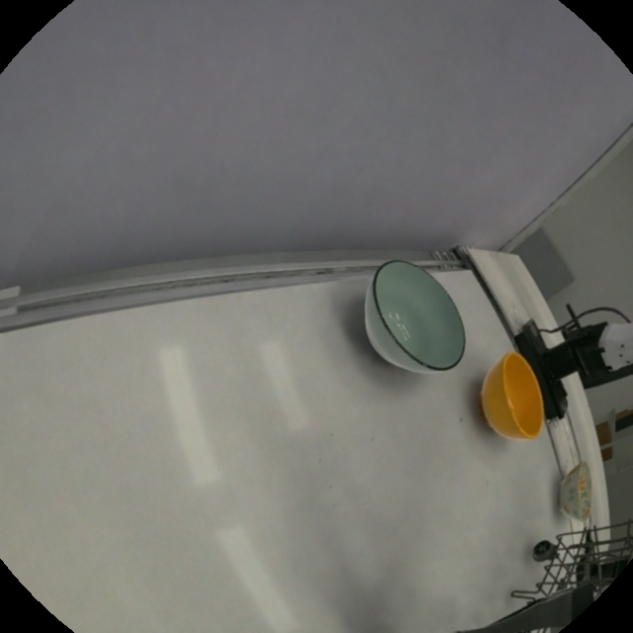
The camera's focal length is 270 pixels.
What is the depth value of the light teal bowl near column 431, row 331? Roughly 0.275 meters.
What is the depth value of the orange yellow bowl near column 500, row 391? About 0.240 meters.
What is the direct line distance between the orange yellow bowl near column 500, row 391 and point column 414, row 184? Looks like 0.251 meters.
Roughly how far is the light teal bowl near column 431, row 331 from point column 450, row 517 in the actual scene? About 0.200 meters apart.
